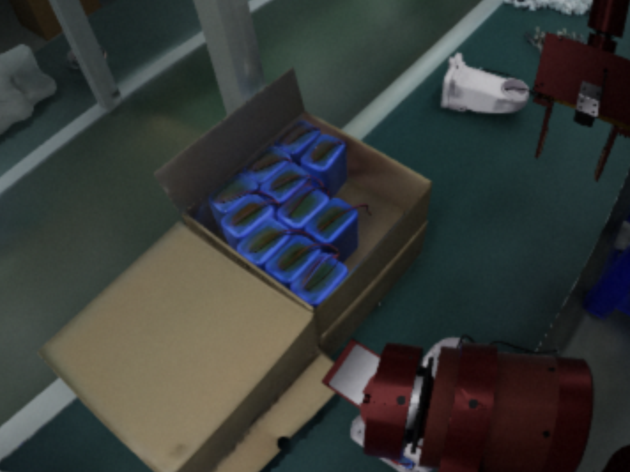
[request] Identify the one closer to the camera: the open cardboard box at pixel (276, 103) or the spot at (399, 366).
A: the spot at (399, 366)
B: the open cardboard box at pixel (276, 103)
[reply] A
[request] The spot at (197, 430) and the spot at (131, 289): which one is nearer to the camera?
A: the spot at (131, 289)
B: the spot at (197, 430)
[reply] B
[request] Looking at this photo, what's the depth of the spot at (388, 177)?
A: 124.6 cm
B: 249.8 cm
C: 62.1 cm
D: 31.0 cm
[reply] C
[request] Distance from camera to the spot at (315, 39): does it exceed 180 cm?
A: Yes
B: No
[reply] B
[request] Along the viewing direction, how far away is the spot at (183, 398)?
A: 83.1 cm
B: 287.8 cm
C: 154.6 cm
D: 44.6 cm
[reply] D
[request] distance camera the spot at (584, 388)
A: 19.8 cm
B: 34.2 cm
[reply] A
